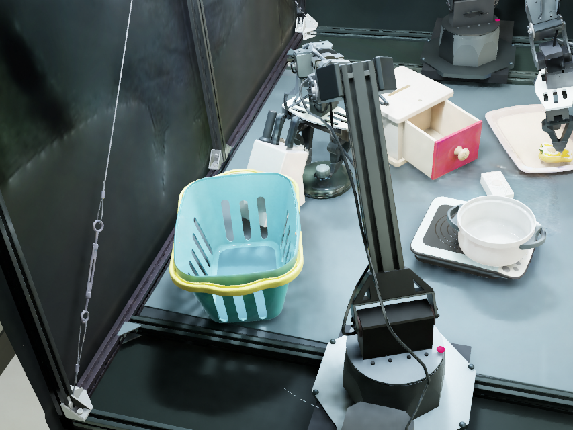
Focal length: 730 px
Okay, pixel (x=367, y=197) versus the white pot @ (x=479, y=225): which one's closer to the camera?
Answer: pixel (x=367, y=197)
Okay, pixel (x=276, y=336) versus pixel (x=447, y=78): which one's closer to the camera?
Answer: pixel (x=276, y=336)
Okay, pixel (x=56, y=139) versus the dark utensil handle @ (x=289, y=146): which one's closer to the camera?
Answer: pixel (x=56, y=139)
Okay, pixel (x=445, y=253) versus pixel (x=384, y=35): which one's closer to the camera?
Answer: pixel (x=445, y=253)
